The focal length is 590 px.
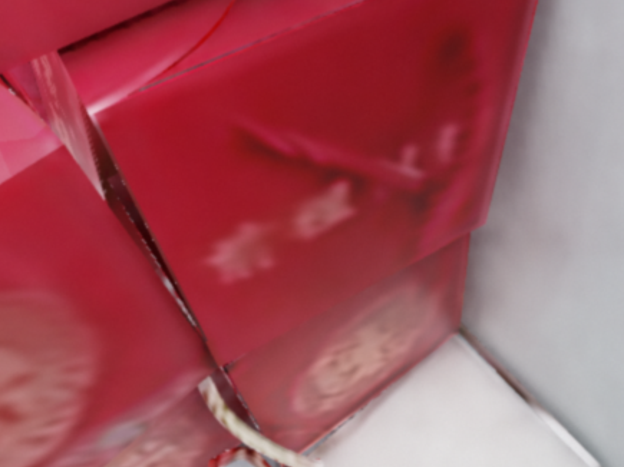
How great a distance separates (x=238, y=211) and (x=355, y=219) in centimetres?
3.3

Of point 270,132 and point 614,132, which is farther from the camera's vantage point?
point 614,132

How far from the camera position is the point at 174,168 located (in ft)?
0.33

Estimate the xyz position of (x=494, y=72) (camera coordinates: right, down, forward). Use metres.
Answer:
(0.040, -0.035, 0.125)

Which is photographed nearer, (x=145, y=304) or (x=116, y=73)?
(x=116, y=73)

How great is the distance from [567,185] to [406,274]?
0.192ft

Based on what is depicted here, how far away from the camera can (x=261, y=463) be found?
231 millimetres

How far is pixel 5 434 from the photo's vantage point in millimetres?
119

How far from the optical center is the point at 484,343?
253mm

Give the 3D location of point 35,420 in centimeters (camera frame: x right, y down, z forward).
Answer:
(-5.5, 3.7, 12.2)

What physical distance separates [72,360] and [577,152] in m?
0.12

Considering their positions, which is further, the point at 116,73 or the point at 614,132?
the point at 614,132

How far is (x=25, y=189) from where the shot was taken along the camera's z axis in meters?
0.09

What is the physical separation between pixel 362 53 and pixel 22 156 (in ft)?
0.19

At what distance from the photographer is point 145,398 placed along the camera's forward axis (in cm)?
14.6

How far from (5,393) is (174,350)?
0.125ft

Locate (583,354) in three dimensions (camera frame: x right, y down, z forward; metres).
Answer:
(0.088, 0.039, 0.190)

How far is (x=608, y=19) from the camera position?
0.366 feet

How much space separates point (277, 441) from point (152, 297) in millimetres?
111

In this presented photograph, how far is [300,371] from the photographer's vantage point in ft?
0.62

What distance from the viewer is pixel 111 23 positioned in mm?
94
